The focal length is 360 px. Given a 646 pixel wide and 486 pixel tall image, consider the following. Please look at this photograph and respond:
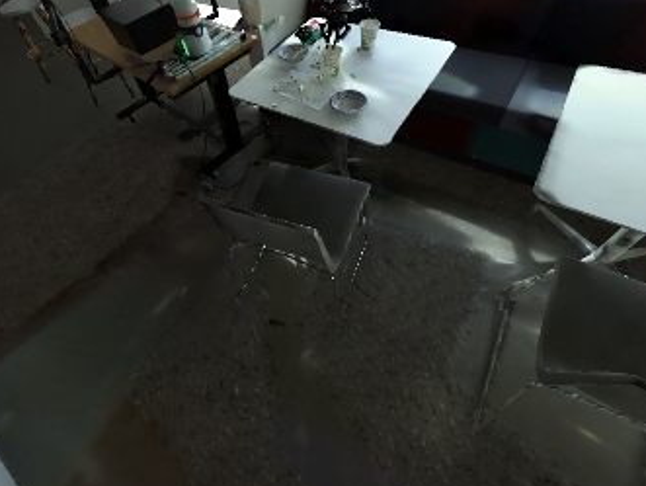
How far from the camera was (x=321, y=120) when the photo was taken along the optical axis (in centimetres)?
137.3

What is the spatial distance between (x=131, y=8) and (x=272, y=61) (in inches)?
34.16

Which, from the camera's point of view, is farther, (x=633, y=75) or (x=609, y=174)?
(x=633, y=75)

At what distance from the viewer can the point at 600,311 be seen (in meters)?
1.29

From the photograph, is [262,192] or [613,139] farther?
[262,192]

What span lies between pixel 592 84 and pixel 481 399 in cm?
124.4

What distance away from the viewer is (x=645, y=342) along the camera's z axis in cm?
124.8

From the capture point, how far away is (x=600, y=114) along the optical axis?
4.404 feet

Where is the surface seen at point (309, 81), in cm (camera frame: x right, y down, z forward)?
(-7.4, -71.7, 151.0)

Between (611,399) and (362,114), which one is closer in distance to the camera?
(611,399)

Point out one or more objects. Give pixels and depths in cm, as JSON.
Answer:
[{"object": "empty blue patterned bowl", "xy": [360, 102], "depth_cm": 141.2}, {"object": "white paper sheet", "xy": [321, 98], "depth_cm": 144.2}]

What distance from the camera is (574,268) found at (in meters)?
1.35

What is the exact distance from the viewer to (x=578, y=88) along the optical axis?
4.656ft

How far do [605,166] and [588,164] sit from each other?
4.4cm

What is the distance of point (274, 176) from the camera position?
1.60 metres

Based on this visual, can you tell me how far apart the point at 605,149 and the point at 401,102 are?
0.65m

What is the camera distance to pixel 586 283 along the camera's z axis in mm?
1327

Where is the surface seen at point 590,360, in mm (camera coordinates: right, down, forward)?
(757, 328, 1237)
